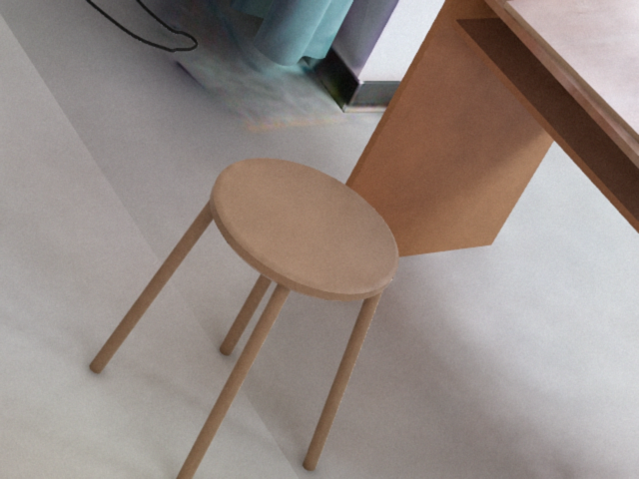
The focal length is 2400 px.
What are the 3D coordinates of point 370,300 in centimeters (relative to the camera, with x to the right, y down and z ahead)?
(8.2, 9.8, 384.0)

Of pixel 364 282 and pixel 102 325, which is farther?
pixel 102 325

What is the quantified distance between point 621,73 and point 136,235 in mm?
947

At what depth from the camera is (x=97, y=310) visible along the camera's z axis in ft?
13.583

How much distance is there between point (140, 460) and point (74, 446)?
113 millimetres

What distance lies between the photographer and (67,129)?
4.518 meters

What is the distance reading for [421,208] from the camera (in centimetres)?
457.1

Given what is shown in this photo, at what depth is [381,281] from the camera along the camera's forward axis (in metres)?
3.753

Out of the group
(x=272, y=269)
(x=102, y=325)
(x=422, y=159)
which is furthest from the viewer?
(x=422, y=159)

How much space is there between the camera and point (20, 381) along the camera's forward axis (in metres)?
3.917

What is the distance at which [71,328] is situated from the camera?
4.074 m

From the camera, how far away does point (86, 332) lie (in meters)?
4.082

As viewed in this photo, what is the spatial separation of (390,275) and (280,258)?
0.200 m

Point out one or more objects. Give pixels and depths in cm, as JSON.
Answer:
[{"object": "stool", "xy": [280, 219], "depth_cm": 376.2}]

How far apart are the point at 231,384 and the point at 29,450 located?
0.340m

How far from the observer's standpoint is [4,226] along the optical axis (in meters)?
4.213

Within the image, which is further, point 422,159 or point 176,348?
point 422,159

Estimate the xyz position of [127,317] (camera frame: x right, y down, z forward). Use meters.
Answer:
(-0.315, 0.129, 3.940)
